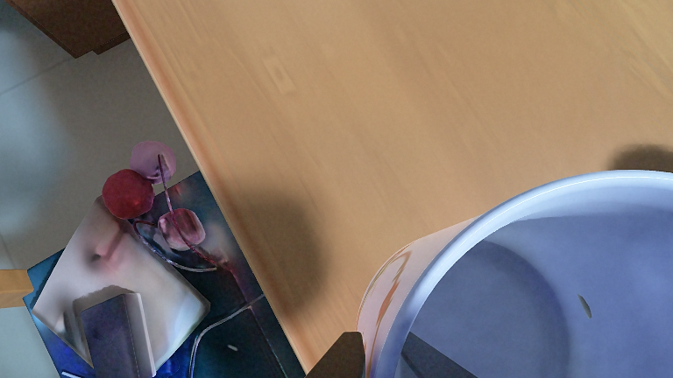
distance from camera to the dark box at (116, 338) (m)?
0.536
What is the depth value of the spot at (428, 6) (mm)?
367
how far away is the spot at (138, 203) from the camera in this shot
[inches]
23.7
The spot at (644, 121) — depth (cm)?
34.8
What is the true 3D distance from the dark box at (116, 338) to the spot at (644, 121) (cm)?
56.9
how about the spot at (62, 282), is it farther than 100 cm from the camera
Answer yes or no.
No.
